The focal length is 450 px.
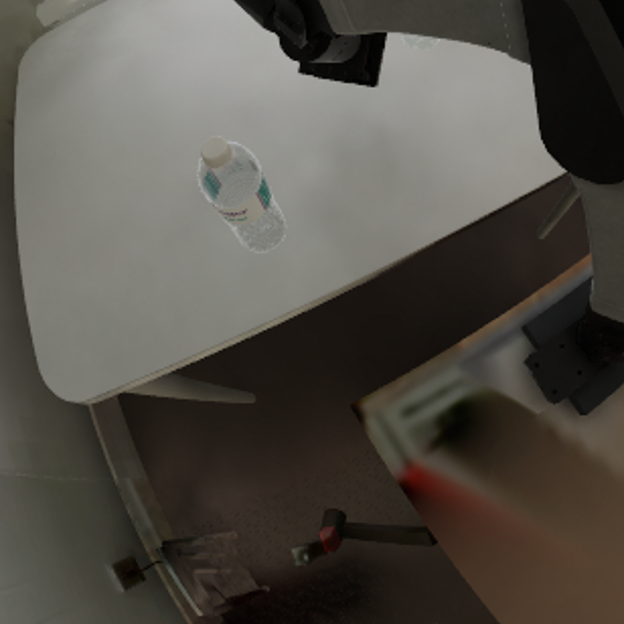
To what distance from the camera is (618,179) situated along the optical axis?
198 mm

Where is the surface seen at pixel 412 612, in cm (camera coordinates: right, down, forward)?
(22.4, 90.8, 111.7)

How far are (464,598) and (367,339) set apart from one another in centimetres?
84.7

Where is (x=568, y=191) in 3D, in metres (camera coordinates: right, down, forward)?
(0.656, -0.287, 0.986)

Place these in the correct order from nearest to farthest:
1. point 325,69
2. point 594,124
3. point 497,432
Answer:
point 594,124, point 325,69, point 497,432

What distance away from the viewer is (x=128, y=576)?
3.091 ft

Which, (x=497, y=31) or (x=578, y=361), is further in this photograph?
(x=578, y=361)

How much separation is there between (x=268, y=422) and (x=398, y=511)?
441 millimetres

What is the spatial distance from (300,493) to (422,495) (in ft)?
2.695

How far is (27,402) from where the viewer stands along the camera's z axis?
0.961 metres

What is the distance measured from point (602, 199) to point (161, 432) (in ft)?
4.489

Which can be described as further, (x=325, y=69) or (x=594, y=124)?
(x=325, y=69)

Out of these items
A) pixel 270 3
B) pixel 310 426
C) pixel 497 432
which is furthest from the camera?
pixel 310 426

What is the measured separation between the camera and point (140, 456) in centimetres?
134.0

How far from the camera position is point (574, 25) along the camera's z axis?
139 mm

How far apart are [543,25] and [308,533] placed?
1.327 meters

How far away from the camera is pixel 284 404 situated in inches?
51.57

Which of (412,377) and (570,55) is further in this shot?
(412,377)

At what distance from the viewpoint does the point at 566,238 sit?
1.267 meters

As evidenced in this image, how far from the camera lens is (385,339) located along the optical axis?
4.275 feet

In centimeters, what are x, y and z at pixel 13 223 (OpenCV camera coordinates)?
(-91.0, -18.5, 114.6)

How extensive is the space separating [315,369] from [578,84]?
46.87 inches

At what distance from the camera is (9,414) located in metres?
0.876
